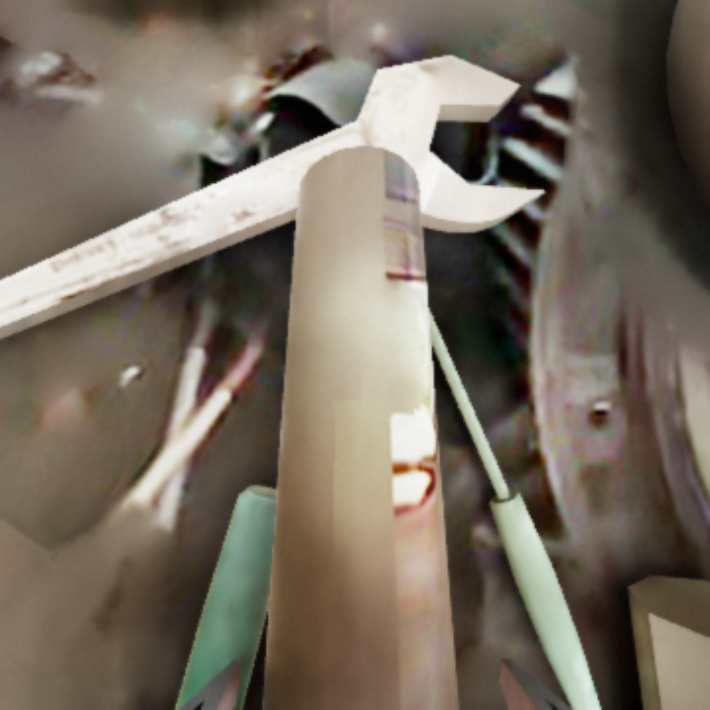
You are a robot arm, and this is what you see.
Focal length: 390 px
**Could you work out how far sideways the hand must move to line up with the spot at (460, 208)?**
The side offset from the fingertips to the spot at (460, 208) works out to 2.9cm right.

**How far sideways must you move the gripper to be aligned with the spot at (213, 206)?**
Relative to the jaws, the side-to-side position of the spot at (213, 206) is 4.2cm left.

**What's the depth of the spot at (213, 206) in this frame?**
The depth at the spot at (213, 206) is 11.2cm.

